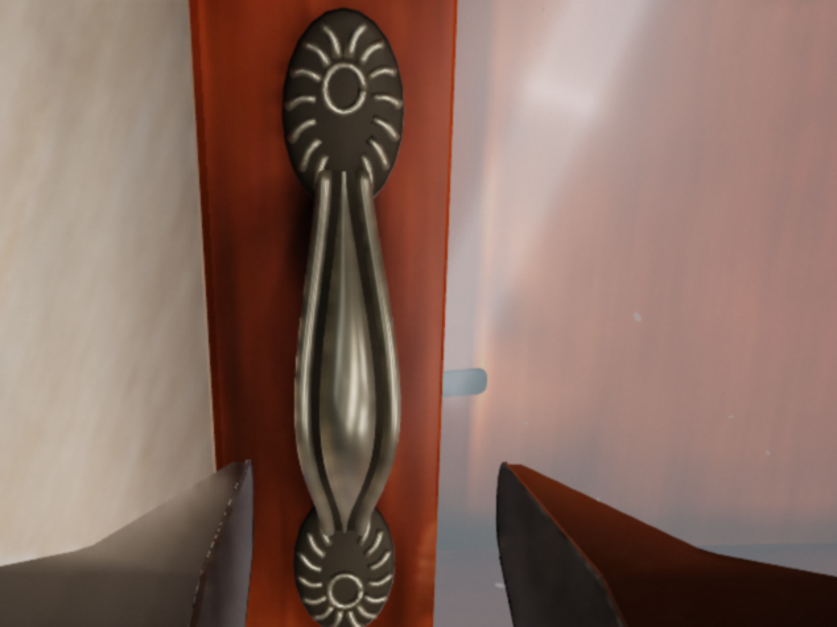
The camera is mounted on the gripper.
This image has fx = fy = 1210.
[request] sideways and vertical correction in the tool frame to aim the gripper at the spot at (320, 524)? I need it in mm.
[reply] Left by 4 millimetres / down by 11 millimetres.
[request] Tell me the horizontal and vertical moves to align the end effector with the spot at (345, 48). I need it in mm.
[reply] Left by 2 millimetres / up by 34 millimetres.
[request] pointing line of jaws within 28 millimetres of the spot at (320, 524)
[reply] Yes.
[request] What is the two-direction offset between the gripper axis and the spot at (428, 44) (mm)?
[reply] Right by 4 millimetres / up by 34 millimetres.
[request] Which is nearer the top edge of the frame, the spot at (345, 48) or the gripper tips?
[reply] The spot at (345, 48).
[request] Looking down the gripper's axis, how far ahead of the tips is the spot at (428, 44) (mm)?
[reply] Approx. 10 millimetres.
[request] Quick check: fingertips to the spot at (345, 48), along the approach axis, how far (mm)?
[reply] Approx. 9 millimetres.
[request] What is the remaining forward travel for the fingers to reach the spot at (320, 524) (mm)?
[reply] Approx. 18 millimetres.
